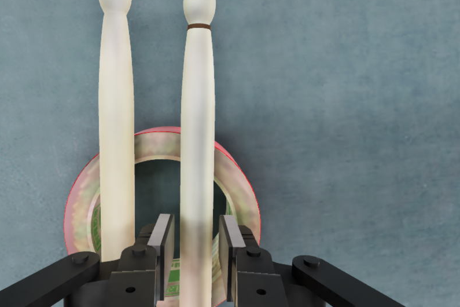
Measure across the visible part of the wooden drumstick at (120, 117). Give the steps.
Real size ~ 1.6 cm
Endpoints: (99, 117), (134, 117)
Apparent size = 134 - 99 = 35 px
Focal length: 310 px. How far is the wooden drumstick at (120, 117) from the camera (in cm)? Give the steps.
Depth = focal length * real size / apparent size = 310 * 1.6 / 35 = 14.2 cm
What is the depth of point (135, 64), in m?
0.193
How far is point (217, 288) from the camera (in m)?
0.165
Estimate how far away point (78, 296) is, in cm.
9.6
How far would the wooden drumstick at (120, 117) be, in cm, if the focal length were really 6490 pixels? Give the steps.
Depth = focal length * real size / apparent size = 6490 * 1.6 / 35 = 296.7 cm
